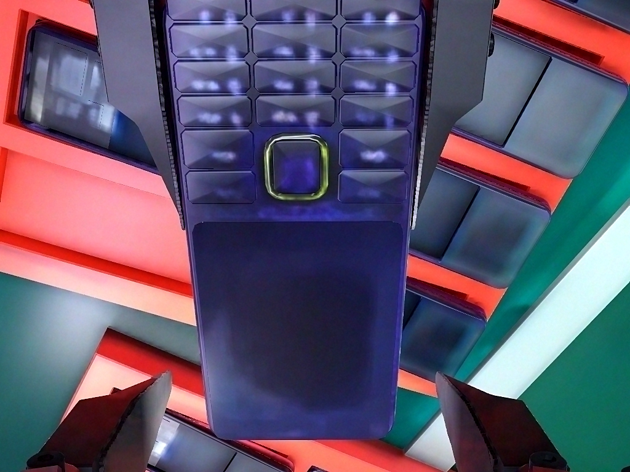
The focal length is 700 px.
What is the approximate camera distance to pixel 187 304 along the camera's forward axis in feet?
1.291

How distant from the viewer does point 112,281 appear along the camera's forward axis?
15.20 inches

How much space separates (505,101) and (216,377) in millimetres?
208

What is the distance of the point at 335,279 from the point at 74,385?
34.4 cm

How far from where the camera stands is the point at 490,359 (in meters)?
0.439

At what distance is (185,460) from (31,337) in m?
0.126

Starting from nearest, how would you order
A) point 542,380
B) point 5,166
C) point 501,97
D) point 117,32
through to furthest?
point 117,32, point 501,97, point 5,166, point 542,380

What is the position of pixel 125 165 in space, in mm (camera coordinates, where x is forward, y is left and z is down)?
(351, 96, -36)

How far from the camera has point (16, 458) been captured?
1.626ft

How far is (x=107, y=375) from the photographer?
1.383 ft

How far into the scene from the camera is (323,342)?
183 millimetres

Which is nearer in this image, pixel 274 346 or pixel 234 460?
pixel 274 346

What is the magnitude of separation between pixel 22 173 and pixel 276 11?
27.2 cm

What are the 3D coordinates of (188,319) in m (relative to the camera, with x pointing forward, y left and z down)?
(0.399, 0.072, 0.048)

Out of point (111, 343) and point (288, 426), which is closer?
point (288, 426)

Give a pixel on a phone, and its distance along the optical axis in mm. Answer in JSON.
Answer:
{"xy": [303, 147], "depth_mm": 153}

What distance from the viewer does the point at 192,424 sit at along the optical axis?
436mm

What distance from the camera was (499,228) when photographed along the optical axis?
1.160 feet
